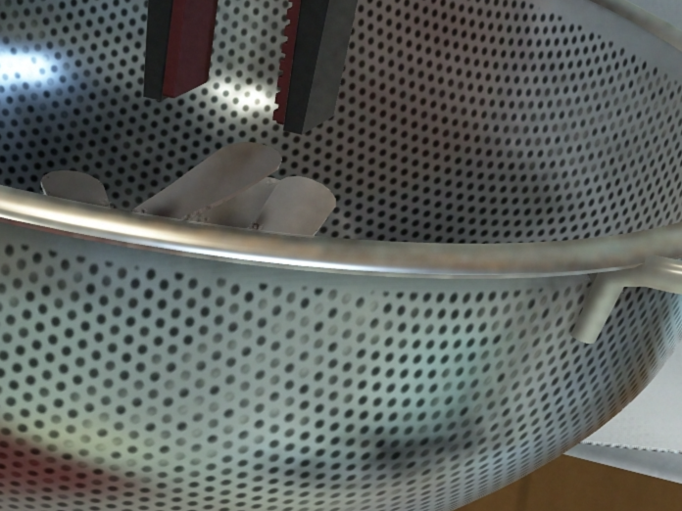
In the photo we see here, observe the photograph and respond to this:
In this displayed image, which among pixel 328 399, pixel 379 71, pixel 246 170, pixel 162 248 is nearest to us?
pixel 162 248

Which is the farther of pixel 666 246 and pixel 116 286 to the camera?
pixel 666 246

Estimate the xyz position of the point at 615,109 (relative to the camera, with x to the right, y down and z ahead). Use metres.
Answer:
(0.066, -0.035, 0.609)

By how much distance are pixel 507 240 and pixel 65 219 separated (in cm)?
23.3

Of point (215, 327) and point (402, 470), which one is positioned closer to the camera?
point (215, 327)

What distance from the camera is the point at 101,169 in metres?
0.652

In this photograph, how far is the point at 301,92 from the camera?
58.9 cm

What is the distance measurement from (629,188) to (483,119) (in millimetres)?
55

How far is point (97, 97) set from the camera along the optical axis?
0.659 meters

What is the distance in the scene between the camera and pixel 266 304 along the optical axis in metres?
0.419

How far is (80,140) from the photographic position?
654 mm

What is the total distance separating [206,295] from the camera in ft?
1.367

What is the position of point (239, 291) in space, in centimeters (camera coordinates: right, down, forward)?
(-1.7, 0.6, 41.7)

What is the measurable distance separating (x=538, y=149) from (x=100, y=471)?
217 millimetres

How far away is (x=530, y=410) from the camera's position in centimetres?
46.2

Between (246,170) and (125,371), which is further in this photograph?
(246,170)

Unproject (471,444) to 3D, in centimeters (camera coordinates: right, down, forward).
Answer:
(2.4, 3.4, 45.9)

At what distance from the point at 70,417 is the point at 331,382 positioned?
0.045m

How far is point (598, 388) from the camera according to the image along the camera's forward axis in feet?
1.559

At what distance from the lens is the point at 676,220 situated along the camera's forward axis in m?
0.574

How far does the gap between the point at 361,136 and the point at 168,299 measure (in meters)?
0.242

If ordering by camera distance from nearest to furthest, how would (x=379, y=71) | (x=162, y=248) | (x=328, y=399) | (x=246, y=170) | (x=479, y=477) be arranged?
1. (x=162, y=248)
2. (x=328, y=399)
3. (x=479, y=477)
4. (x=246, y=170)
5. (x=379, y=71)

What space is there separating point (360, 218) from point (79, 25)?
91mm
